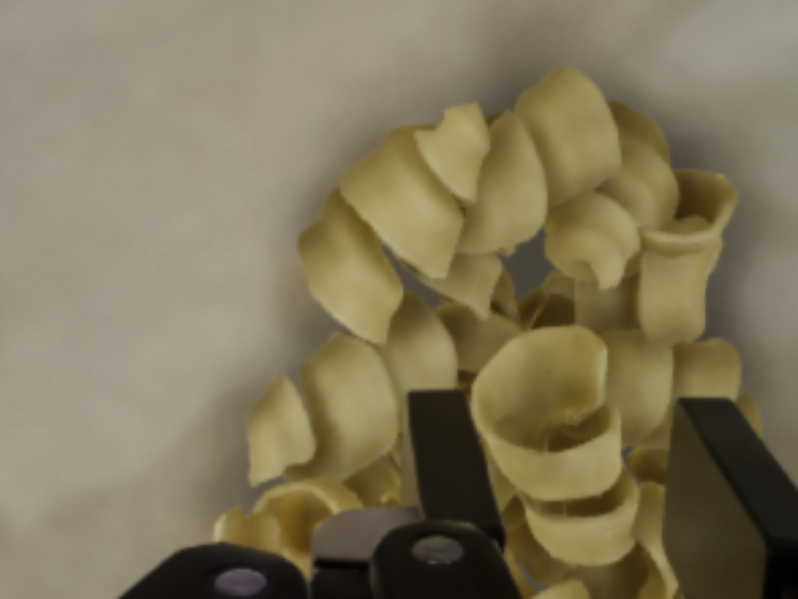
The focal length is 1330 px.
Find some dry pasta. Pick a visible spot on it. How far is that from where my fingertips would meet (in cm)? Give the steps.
Where the fingertips would meet: at (562, 463), depth ≈ 16.8 cm
Dry pasta: at (589, 540), depth ≈ 19.8 cm
Ahead = object depth − fingertip depth = 19.8 − 16.8 = 3.0 cm
Right of the fingertips ≈ 1.0 cm
Down from the fingertips ≈ 1.7 cm
Straight-line distance = √(ahead² + right² + down²) = √(3.0² + 1.0² + 1.7²) = 3.6 cm
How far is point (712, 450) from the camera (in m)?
0.147
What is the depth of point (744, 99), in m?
0.211
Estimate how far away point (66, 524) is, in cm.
17.5
